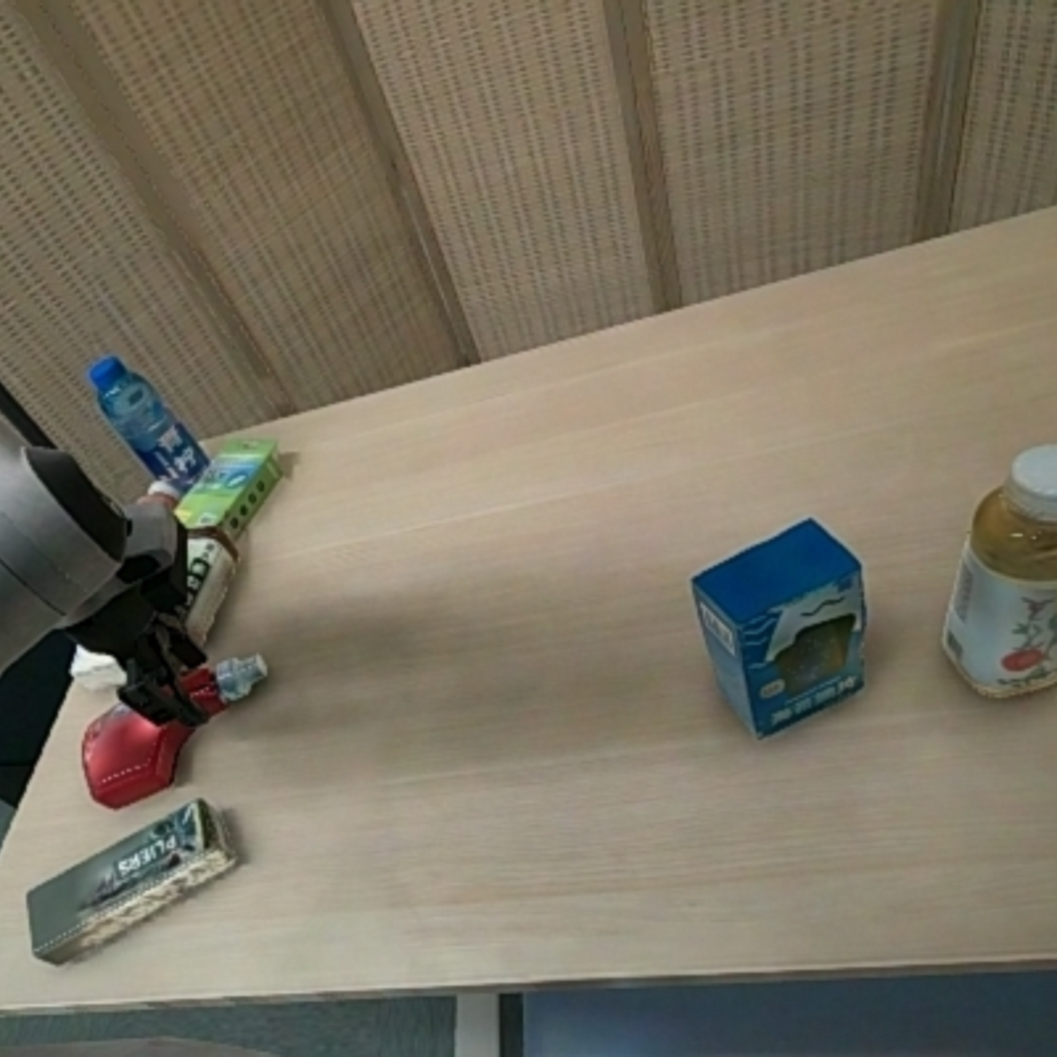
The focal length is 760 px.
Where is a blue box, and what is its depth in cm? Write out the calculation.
Position in the image: (770, 656)
Edges: (713, 665), (863, 590)
Size in pixels = √((863 - 713)² + (665 - 590)²) = 168 px
Actual size ≈ 11.2 cm
Depth = focal length × actual size / size in pixels = 760 × 11.2 / 168 = 50.7 cm
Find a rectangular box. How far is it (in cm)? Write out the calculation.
Position in the image: (75, 912)
Edges: (31, 935), (224, 825)
Size in pixels = √((224 - 31)² + (935 - 825)²) = 222 px
Actual size ≈ 16.7 cm
Depth = focal length × actual size / size in pixels = 760 × 16.7 / 222 = 57.2 cm
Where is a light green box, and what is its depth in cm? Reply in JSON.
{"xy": [233, 503], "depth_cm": 89.5}
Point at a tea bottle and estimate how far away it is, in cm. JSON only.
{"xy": [1021, 635], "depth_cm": 45.2}
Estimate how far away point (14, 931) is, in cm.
64.5
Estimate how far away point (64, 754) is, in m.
0.765
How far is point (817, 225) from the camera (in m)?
1.529
